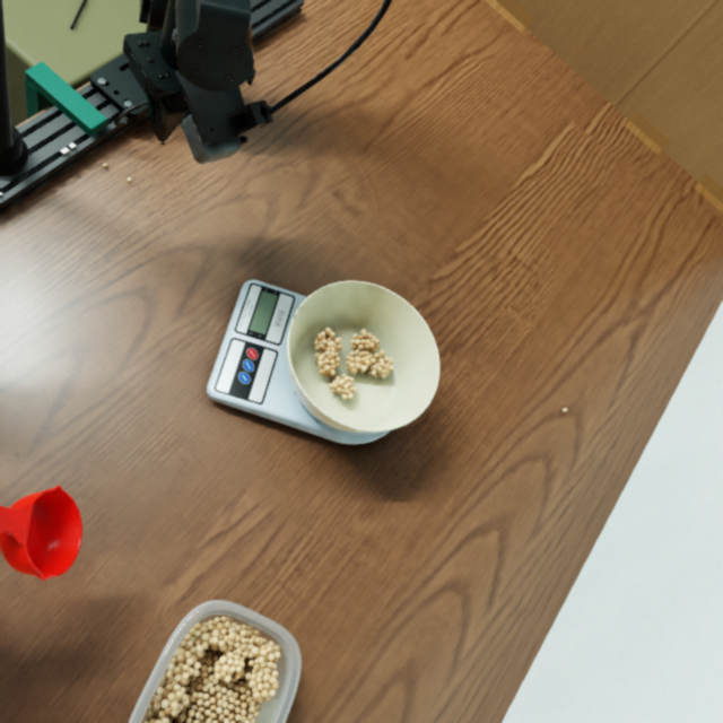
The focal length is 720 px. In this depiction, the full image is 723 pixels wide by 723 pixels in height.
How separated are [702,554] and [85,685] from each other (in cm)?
57.9

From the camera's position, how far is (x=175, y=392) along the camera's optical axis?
76.5 cm

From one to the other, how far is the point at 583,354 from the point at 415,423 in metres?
0.285

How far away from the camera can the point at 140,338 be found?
773 mm

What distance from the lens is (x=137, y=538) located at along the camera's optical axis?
697 millimetres

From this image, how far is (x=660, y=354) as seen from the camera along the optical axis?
1037 mm

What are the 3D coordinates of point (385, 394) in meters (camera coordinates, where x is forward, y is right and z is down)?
(0.807, 0.027, 0.037)

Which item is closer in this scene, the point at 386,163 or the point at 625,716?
the point at 625,716

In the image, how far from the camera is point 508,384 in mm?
922

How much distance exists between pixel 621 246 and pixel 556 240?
0.390ft

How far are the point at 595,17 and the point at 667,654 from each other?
95.1cm

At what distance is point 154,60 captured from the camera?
2.052 ft

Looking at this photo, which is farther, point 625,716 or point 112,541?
point 112,541

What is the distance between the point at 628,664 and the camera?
2.159ft

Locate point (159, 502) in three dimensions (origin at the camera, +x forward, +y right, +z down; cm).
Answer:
(71.7, -20.0, 13.9)

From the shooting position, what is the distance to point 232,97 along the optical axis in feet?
2.115

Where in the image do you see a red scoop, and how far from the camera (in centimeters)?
(40, 548), 57.2 centimeters

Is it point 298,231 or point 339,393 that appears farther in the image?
point 298,231
